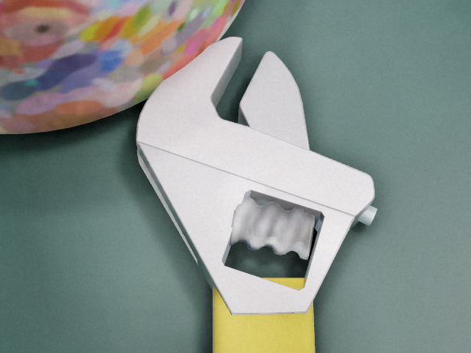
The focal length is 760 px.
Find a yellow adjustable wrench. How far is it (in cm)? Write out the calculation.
Pixel: (232, 165)
Endpoints: (179, 233), (354, 168)
Size in the image = √((354 − 179)² + (233 − 168)²) = 187 px
True size ≈ 3.9 cm
Distance from the camera = focal length × true size ÷ size in the image = 760 × 3.9 ÷ 187 = 15.9 cm
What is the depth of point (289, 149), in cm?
16.4
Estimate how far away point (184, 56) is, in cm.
16.8
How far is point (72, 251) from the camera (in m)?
0.17
